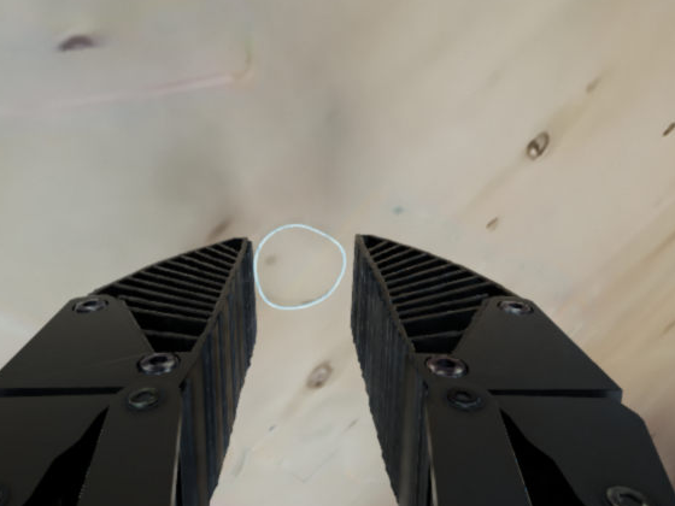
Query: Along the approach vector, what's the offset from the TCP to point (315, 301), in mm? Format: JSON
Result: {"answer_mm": 37}
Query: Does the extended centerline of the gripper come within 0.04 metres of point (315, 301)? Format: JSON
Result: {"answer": true}
